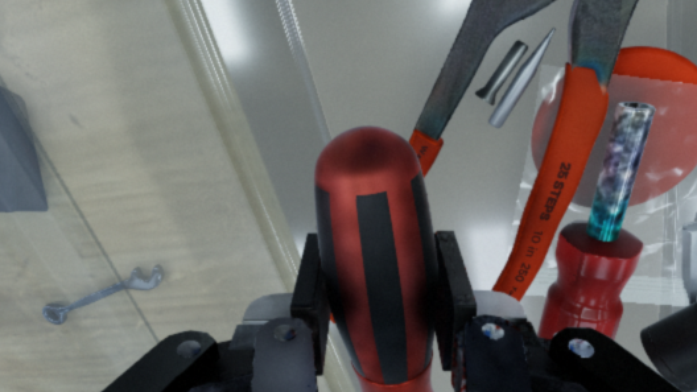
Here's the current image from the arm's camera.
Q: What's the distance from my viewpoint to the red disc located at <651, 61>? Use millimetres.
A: ~136 mm
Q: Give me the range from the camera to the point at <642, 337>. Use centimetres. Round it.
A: ~18 cm
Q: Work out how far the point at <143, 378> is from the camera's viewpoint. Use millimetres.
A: ~82 mm
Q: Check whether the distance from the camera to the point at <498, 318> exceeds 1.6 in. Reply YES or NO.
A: YES
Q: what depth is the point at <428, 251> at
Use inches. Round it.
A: ~4 in
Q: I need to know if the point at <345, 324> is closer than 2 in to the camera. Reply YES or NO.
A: NO
